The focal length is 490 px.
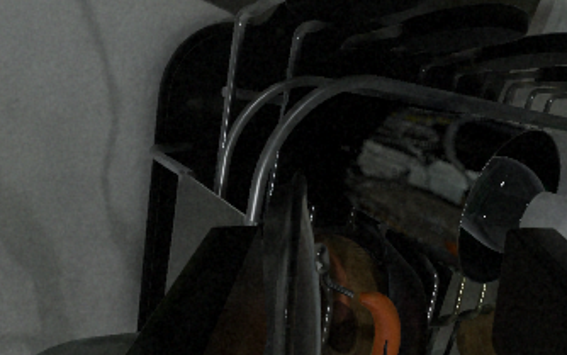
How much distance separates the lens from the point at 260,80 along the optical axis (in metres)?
0.30

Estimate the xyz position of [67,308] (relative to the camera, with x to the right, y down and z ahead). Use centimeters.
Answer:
(-11.8, 7.4, 28.0)

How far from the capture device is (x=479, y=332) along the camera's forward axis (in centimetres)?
40.5

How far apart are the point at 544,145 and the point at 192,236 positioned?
155 millimetres

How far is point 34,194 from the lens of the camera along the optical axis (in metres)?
0.26

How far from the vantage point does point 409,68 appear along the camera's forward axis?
13.98 inches

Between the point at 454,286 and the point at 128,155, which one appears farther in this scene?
the point at 454,286

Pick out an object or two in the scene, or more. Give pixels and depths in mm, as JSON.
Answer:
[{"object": "dish rack", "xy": [218, 72], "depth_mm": 281}]

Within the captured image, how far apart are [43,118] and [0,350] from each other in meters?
0.13

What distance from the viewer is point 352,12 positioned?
19.3 cm

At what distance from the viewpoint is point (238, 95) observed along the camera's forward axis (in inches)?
9.19

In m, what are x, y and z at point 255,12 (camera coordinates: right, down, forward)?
(-0.009, -0.065, 0.211)

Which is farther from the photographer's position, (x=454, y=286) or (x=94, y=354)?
(x=454, y=286)

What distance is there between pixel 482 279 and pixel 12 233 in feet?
0.74

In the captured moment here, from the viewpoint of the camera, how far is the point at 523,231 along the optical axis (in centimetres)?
6.8

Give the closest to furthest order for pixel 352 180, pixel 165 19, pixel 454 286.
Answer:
1. pixel 352 180
2. pixel 165 19
3. pixel 454 286

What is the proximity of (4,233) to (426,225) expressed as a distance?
20.2 centimetres

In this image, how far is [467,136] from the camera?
0.19 m
